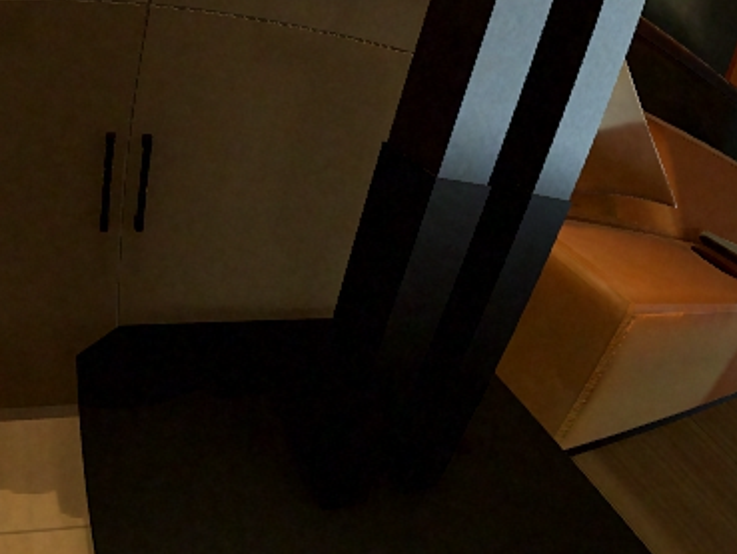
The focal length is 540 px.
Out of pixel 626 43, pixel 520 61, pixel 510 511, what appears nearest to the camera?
pixel 520 61

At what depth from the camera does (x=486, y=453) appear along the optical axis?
65.4 centimetres

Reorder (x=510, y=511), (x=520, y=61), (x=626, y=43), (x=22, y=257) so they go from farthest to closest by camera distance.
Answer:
1. (x=22, y=257)
2. (x=510, y=511)
3. (x=626, y=43)
4. (x=520, y=61)

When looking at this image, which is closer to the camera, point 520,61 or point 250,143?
point 520,61

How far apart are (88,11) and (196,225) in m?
0.331

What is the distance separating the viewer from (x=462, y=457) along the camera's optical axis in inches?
25.07

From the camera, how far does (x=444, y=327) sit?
1.639ft

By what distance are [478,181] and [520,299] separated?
136 millimetres

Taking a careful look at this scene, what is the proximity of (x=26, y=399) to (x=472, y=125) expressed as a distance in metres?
0.782

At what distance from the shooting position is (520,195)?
41.7 centimetres

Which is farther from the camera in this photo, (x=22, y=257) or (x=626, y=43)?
(x=22, y=257)

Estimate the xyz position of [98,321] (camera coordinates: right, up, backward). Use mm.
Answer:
(-401, -58, -735)

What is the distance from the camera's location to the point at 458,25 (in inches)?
13.38

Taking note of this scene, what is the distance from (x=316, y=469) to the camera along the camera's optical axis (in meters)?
0.522

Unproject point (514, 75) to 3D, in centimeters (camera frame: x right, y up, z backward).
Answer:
(9.8, 13.8, -34.3)

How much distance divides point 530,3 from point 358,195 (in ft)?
1.739

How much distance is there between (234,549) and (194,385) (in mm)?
234

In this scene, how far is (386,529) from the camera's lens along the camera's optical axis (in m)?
0.509

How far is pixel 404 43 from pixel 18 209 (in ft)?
1.867

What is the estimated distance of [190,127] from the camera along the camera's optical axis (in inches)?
26.00

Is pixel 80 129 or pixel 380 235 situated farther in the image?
pixel 80 129

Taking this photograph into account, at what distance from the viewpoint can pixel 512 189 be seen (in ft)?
1.393

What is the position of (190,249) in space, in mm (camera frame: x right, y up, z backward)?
(-255, 43, -750)
